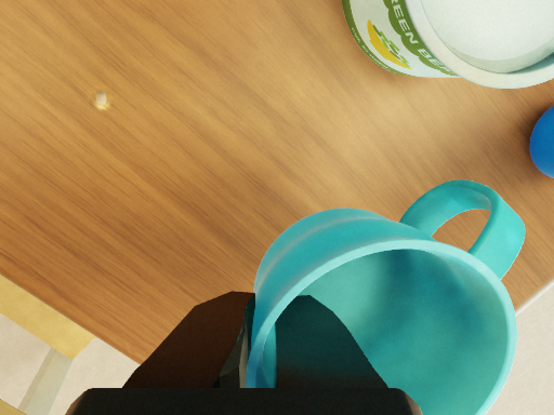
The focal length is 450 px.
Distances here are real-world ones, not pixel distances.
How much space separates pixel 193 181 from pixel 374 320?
0.083m

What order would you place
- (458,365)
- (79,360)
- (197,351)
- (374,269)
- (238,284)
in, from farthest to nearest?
(79,360) > (238,284) > (374,269) > (458,365) > (197,351)

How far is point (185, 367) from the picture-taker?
0.068m

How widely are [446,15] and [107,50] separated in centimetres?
10.7

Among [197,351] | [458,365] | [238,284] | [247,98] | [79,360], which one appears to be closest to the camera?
[197,351]

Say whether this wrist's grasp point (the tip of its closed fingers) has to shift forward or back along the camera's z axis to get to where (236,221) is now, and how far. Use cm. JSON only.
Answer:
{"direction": "forward", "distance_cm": 7.2}

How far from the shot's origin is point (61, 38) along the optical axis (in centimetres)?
14.8

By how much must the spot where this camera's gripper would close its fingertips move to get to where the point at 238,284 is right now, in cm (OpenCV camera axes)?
(-1.3, 0.2, 8.1)

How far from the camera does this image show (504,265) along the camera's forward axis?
9.0 centimetres

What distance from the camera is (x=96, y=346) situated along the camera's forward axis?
3.146 ft

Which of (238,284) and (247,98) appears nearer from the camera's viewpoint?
(247,98)

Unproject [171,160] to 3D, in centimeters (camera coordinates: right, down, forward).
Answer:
(-3.9, -1.7, 16.6)

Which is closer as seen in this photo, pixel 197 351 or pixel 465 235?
pixel 197 351

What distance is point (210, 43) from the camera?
155mm

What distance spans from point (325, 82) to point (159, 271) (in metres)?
0.097

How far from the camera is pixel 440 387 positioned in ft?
0.359

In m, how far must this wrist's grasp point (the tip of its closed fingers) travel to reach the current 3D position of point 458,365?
0.048

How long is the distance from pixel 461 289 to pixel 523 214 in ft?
0.366

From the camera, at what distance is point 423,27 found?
0.110 m

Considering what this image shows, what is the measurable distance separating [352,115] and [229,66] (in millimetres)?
49

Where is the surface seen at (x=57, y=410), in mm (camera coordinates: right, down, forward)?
(-485, 449, 993)

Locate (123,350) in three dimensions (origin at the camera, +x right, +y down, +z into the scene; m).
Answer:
(-0.064, 0.060, 0.188)

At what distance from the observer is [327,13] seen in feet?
0.518

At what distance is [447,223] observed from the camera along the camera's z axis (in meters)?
0.191

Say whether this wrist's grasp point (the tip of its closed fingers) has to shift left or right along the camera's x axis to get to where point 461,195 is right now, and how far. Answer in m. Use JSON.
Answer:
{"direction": "right", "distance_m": 0.047}

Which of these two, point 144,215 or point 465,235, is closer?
point 144,215

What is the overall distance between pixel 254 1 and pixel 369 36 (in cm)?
4.1
